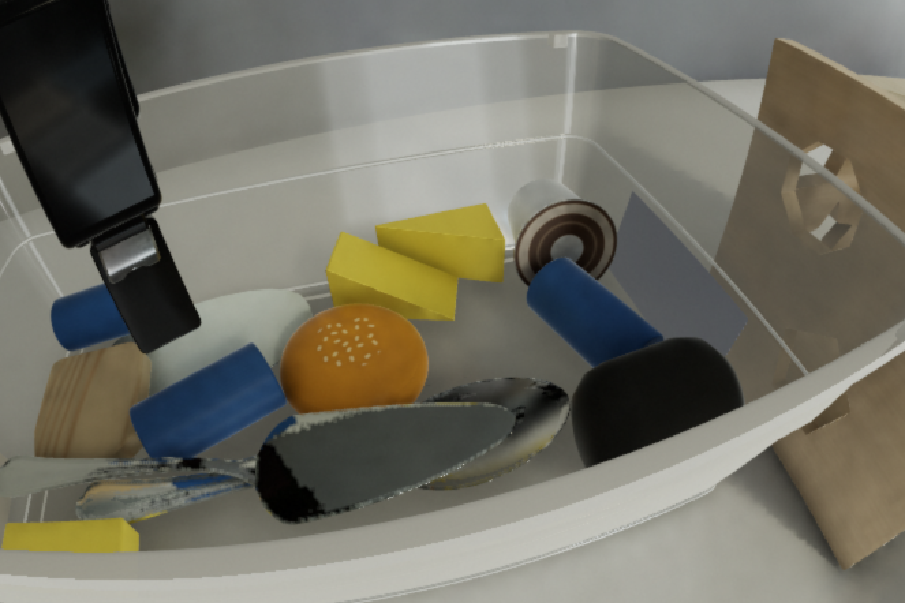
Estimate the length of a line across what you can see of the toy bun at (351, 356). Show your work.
Real size: about 6.0 cm
Opposite edges: (280, 363), (425, 349)
Size in the image = sqrt((425 - 280)^2 + (363 - 349)^2) = 146 px
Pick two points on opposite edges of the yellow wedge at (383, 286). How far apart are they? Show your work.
Real size: about 6.2 cm
Opposite edges: (327, 264), (454, 315)
Size in the image = sqrt((454 - 327)^2 + (315 - 264)^2) = 137 px
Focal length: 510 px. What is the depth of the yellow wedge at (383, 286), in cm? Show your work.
Distance from the camera = focal length * real size / size in the image = 510 * 6.2 / 137 = 23.1 cm
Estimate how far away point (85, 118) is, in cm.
8.5
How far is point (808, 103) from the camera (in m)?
0.131
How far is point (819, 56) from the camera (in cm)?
12.5
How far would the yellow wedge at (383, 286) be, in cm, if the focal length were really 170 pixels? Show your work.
Distance from the camera = focal length * real size / size in the image = 170 * 6.2 / 137 = 7.7 cm
